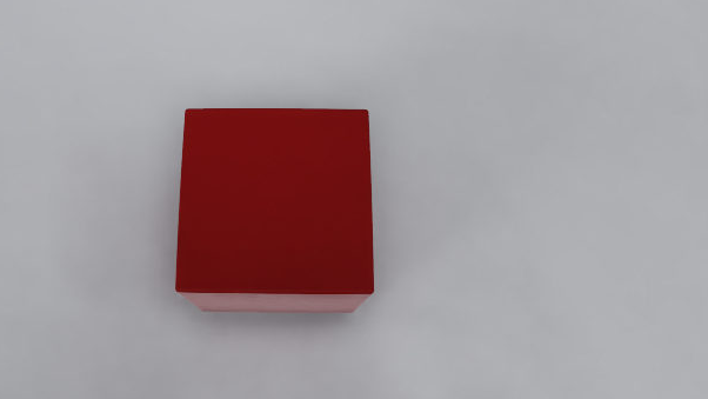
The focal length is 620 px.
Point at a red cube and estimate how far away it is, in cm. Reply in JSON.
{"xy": [301, 198], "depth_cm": 15.1}
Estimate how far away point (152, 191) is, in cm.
20.0
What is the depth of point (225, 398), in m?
0.184
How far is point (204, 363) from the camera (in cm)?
18.7
